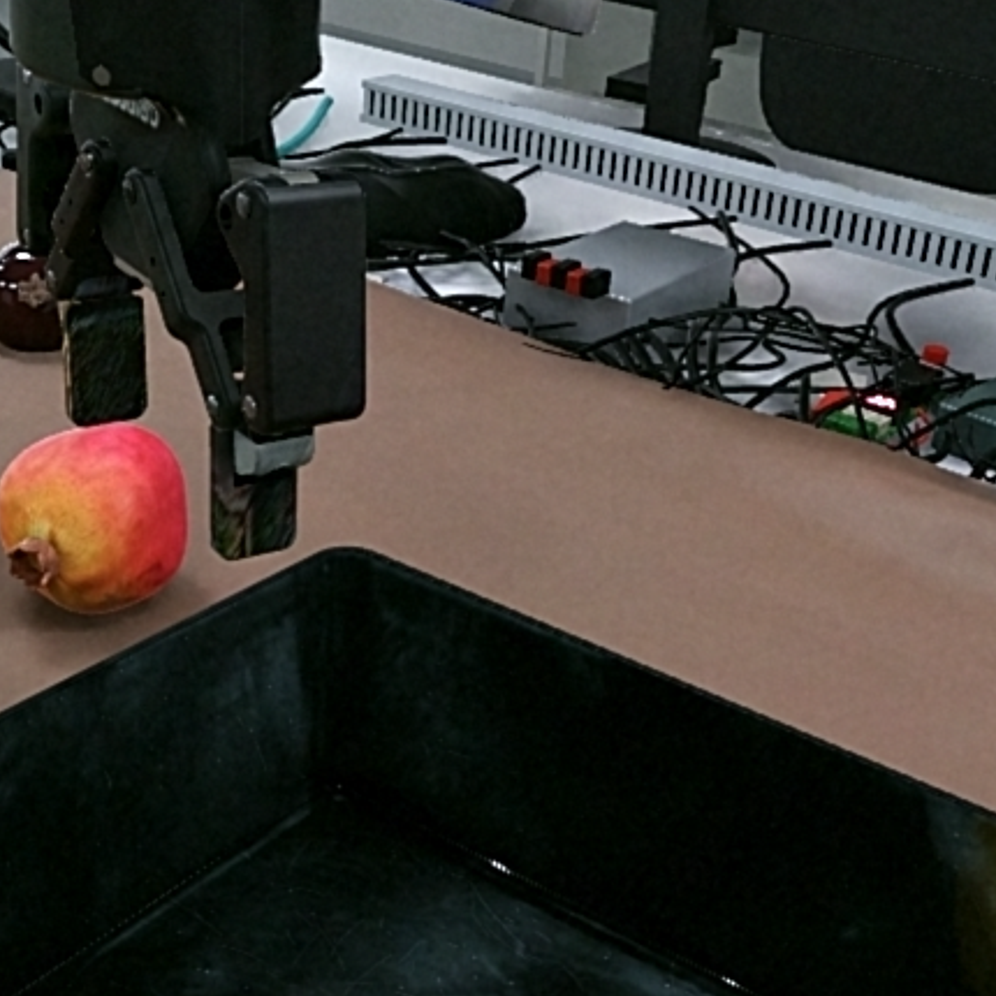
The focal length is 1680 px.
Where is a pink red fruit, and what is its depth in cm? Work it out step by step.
Position in the image: (91, 520)
Edges: (0, 535), (187, 506)
Apparent size = √((187 − 0)² + (535 − 506)²) = 189 px
True size ≈ 7.5 cm
Depth = focal length × true size / apparent size = 1680 × 7.5 / 189 = 66.7 cm
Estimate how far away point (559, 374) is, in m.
1.003
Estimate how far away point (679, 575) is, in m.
0.788
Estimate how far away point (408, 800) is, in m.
0.583
